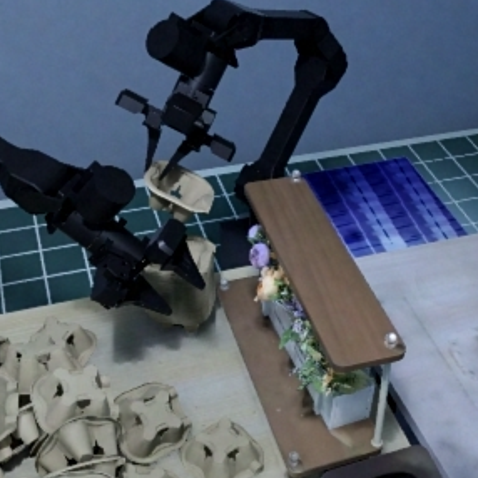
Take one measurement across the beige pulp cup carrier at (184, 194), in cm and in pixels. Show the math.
Real span ≈ 10.8 cm
Edge pixels: (144, 177), (210, 206)
Span in pixels = sqrt((210 - 144)^2 + (206 - 177)^2) = 72 px
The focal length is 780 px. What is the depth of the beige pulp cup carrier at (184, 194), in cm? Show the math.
Distance = focal length * real span / span in pixels = 780 * 10.8 / 72 = 117.0 cm
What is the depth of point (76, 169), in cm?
104.6
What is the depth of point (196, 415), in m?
1.185
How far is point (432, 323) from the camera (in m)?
1.359
